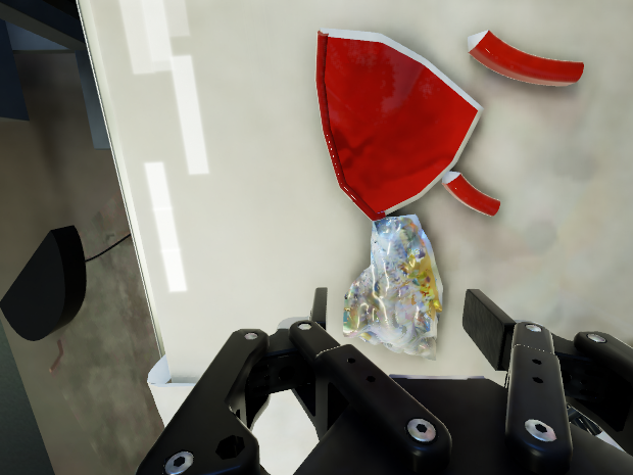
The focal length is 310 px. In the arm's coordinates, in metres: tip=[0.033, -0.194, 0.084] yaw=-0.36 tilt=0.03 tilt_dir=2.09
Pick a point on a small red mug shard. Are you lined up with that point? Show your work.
Small red mug shard: at (518, 65)
Spot straight below the gripper: (387, 286)
Error right in the image ≈ 0.052 m
Error up in the image ≈ 0.116 m
Image right, in the arm's axes = (cos(yaw), sin(yaw)) = (cos(-0.36), sin(-0.36)) = (0.936, -0.352)
Image up, in the arm's axes = (-sin(yaw), cos(yaw)) = (0.352, 0.936)
Move = error right · image right + error up · image up = 0.052 · (0.936, -0.352) + 0.116 · (0.352, 0.936) = (0.090, 0.090) m
Goal = tip + move = (0.033, -0.194) + (0.090, 0.090) = (0.123, -0.104) m
Length of the move = √(0.090² + 0.090²) = 0.127 m
Lined up (within 0.02 m)? 0.127 ≥ 0.02, so no
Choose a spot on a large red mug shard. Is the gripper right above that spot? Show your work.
Large red mug shard: at (415, 136)
Spot straight below the gripper: (387, 286)
Error right in the image ≈ 0.008 m
Error up in the image ≈ 0.085 m
Image right, in the arm's axes = (cos(yaw), sin(yaw)) = (cos(-0.36), sin(-0.36)) = (0.936, -0.352)
Image up, in the arm's axes = (-sin(yaw), cos(yaw)) = (0.352, 0.936)
Move = error right · image right + error up · image up = 0.008 · (0.936, -0.352) + 0.085 · (0.352, 0.936) = (0.037, 0.077) m
Goal = tip + move = (0.033, -0.194) + (0.037, 0.077) = (0.070, -0.117) m
Length of the move = √(0.037² + 0.077²) = 0.085 m
Lined up (within 0.02 m)? 0.085 ≥ 0.02, so no
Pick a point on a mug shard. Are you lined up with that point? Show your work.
Mug shard: at (483, 202)
Spot straight below the gripper: (387, 286)
Error right in the image ≈ 0.044 m
Error up in the image ≈ 0.053 m
Image right, in the arm's axes = (cos(yaw), sin(yaw)) = (cos(-0.36), sin(-0.36)) = (0.936, -0.352)
Image up, in the arm's axes = (-sin(yaw), cos(yaw)) = (0.352, 0.936)
Move = error right · image right + error up · image up = 0.044 · (0.936, -0.352) + 0.053 · (0.352, 0.936) = (0.060, 0.034) m
Goal = tip + move = (0.033, -0.194) + (0.060, 0.034) = (0.093, -0.160) m
Length of the move = √(0.060² + 0.034²) = 0.069 m
Lined up (within 0.02 m)? 0.069 ≥ 0.02, so no
